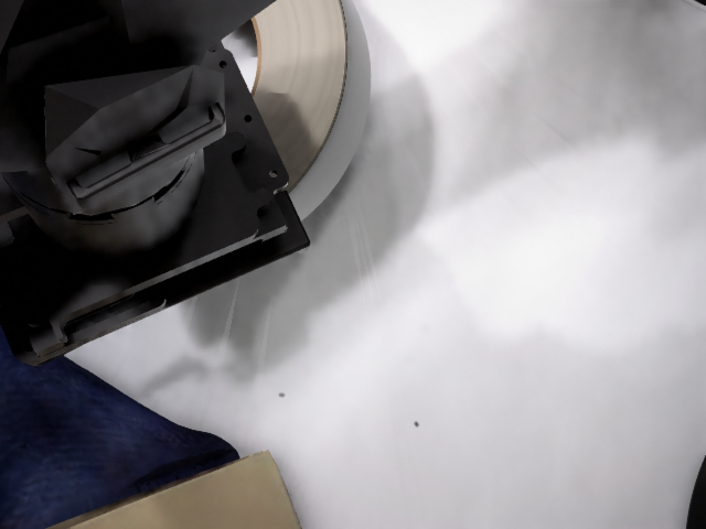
Q1. Which is closer to where the photo was taken from, the spot at pixel column 692, row 150 or the spot at pixel column 49, row 49?
A1. spot at pixel column 49, row 49

Q2. Which is closer to where the photo was taken from, the spot at pixel column 435, row 456 or the spot at pixel column 38, row 133?
A2. spot at pixel column 38, row 133

Q3. Which is closer to where the photo was taken from, the spot at pixel column 280, row 413 or the spot at pixel column 193, row 148?
A3. spot at pixel column 193, row 148

Q4. Guess how far the spot at pixel column 441, row 244 is from the lens. In cm, please.
A4. 48.9

